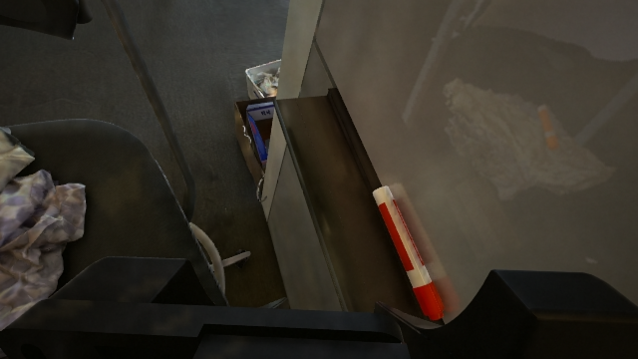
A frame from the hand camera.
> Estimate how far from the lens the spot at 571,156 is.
4.6 in.
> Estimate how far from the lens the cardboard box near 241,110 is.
43.9 in.
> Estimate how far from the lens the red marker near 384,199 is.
9.4 in.
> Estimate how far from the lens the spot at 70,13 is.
8.6 in.
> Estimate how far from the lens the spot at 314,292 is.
23.6 in.
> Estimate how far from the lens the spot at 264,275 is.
40.7 in.
